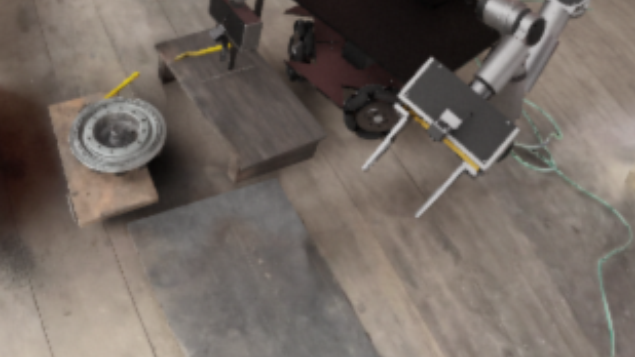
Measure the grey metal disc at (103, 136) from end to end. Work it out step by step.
Physical size ~ 21.3 cm
Endpoints: (67, 136), (165, 136)
Apparent size = 165 - 67 = 98 px
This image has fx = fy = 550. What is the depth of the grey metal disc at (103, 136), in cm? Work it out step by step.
Distance from the camera = focal length * physical size / apparent size = 550 * 21.3 / 98 = 119.5 cm
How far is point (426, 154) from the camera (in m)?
1.42
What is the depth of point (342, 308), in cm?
114.2
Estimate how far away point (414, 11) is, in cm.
122.2
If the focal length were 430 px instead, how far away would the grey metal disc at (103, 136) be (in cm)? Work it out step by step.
Distance from the camera = focal length * physical size / apparent size = 430 * 21.3 / 98 = 93.5 cm
